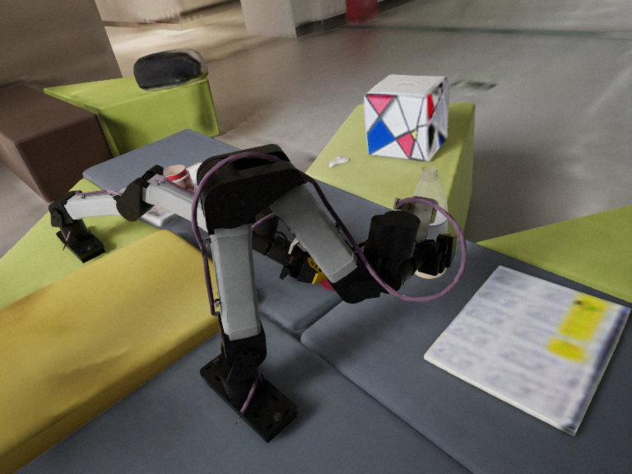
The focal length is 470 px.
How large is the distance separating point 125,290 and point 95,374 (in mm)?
237

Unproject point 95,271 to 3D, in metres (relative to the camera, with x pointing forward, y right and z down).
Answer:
(1.134, -0.533, 0.085)

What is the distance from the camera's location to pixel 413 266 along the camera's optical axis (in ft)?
2.55

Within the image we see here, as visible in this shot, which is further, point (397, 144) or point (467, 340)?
point (397, 144)

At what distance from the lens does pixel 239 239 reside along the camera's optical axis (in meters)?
0.61

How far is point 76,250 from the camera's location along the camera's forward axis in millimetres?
1262

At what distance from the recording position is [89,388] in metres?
0.83

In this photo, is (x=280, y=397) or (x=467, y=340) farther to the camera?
(x=467, y=340)

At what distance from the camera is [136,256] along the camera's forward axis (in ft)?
3.83

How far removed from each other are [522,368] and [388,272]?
27.6cm

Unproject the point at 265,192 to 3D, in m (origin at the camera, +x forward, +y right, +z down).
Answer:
(0.573, -0.062, -0.054)

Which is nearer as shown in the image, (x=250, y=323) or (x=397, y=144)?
(x=250, y=323)

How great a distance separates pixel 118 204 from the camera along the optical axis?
1.10 metres

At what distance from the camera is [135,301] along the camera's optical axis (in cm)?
101.4

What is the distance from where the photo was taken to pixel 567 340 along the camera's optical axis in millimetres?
799

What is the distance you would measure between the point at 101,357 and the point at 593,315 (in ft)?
2.98

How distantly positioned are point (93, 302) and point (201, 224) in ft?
0.95

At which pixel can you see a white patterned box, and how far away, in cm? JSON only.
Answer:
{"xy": [402, 129], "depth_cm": 142.6}
